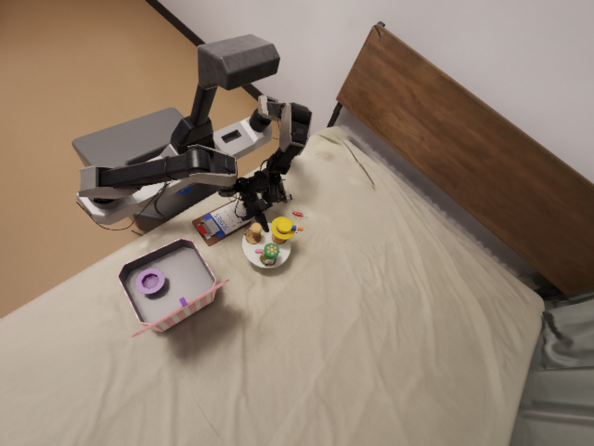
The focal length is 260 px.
distance from camera to the boater near 281,225?
Answer:
That's 88.4 cm.
Checking: how far is the hat box near 180,287 from the boater near 281,225?
Answer:
About 37.4 cm.
From where this photo was taken, how far away is the hat box near 180,287?
Answer:
Its depth is about 81.2 cm.
Which object lies further away from the lens, the spot at 491,301 or the spot at 554,12?
Answer:
The spot at 491,301 is further.
camera to the clipboard near 204,229 distance pls
Answer:
Estimated at 96.6 cm.
Compute the norm of the vector from the spot at 408,61 to the clipboard near 204,229.
Answer:
I'd say 114.1 cm.
